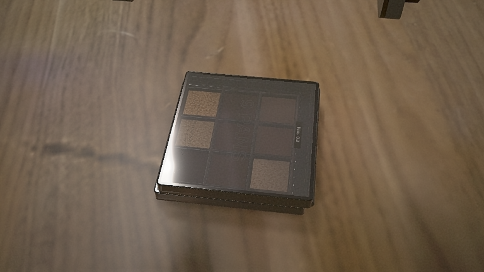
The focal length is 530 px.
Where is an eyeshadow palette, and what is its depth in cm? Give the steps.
Location: (213, 159)
Edge pixels: (168, 134), (316, 149)
Size in pixels = √((316 - 168)² + (149 - 134)²) = 149 px
True size ≈ 6.7 cm
Distance = focal length · true size / size in pixels = 530 · 6.7 / 149 = 23.8 cm
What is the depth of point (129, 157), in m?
0.249
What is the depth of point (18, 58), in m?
0.291
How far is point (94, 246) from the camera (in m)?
0.221
